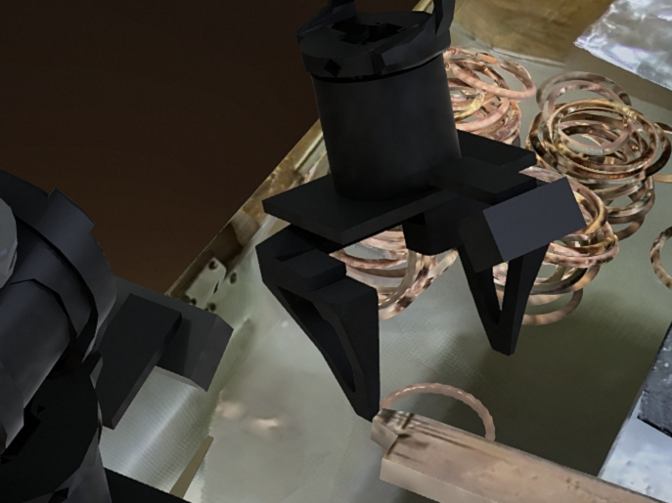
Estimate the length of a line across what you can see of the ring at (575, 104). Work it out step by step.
Physical span ≈ 5.6 cm
Edge pixels: (549, 122), (657, 149)
Span in the image = √((657 − 549)² + (149 − 122)²) = 111 px
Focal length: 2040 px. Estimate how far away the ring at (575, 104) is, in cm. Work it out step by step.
Depth = focal length × physical span / span in the image = 2040 × 5.6 / 111 = 102.9 cm
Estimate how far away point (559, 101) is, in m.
1.15
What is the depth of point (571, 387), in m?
0.97
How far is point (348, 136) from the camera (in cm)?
85.5
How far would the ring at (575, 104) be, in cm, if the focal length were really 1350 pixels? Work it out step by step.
Depth = focal length × physical span / span in the image = 1350 × 5.6 / 111 = 68.1 cm
